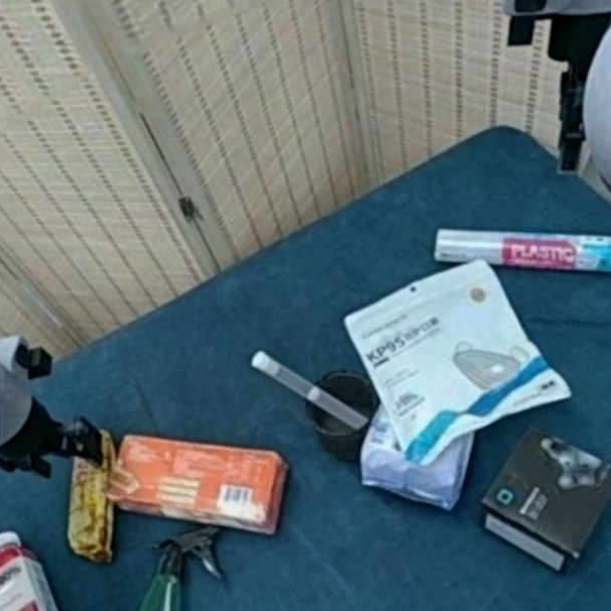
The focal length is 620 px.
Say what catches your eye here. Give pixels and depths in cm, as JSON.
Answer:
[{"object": "orange box", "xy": [246, 502], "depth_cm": 72.8}, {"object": "plastic wrap roll", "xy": [475, 249], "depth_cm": 90.0}, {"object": "black box", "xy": [551, 518], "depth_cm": 63.5}, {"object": "clear stoppered test tube", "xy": [297, 386], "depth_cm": 73.1}]

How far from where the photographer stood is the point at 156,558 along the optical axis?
76.0 centimetres

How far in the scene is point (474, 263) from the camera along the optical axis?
81.7 centimetres

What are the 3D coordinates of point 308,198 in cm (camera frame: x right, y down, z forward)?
(-0.3, -21.9, 129.4)

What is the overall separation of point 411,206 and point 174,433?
20.40 inches

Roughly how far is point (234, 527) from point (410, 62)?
0.885 metres

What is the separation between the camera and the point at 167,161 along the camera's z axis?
2.911 feet

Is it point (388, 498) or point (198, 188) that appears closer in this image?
point (388, 498)

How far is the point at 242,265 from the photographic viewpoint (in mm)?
1021

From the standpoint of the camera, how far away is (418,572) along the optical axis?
699mm

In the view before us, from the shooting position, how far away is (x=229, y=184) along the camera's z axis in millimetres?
1039

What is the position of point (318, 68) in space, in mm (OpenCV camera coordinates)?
(15, -439, 1182)

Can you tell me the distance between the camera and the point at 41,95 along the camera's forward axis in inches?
31.58

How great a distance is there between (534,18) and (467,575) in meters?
0.597

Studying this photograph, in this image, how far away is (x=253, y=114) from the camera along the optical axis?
1044 mm

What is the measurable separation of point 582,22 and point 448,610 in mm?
631
